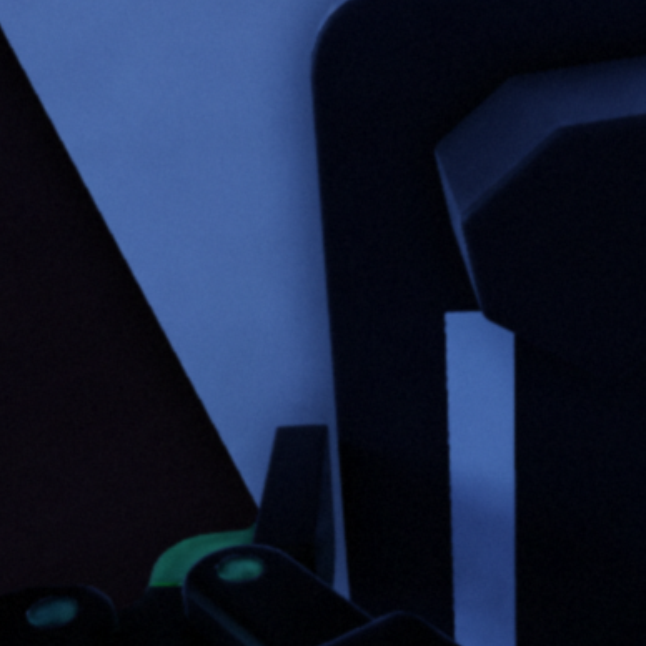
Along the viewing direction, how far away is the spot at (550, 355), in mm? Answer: 149 millimeters
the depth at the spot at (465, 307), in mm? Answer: 147 millimeters
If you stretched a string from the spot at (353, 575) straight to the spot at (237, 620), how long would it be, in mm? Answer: 55 millimeters
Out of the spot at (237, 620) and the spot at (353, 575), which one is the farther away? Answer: the spot at (353, 575)
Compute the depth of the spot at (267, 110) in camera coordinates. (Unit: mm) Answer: 155 millimeters
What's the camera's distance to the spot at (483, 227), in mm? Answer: 109 millimeters
